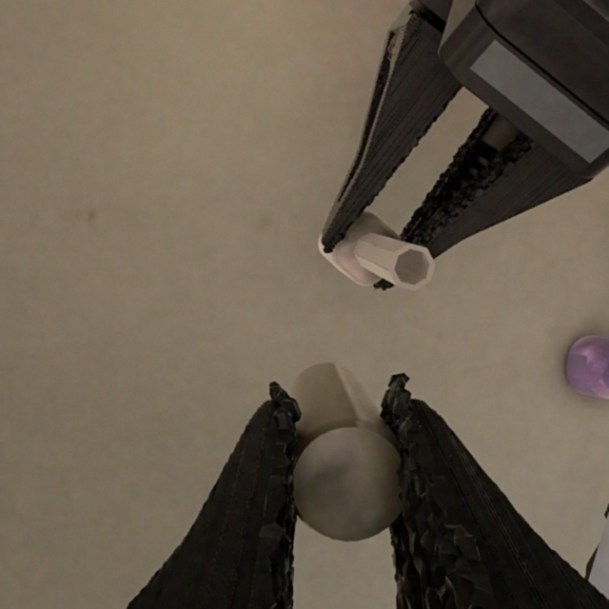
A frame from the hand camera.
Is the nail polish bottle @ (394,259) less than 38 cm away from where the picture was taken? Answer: Yes
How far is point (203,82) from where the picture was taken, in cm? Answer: 30.2 cm
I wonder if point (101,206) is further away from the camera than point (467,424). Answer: No
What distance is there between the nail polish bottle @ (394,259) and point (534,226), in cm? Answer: 21.8 cm
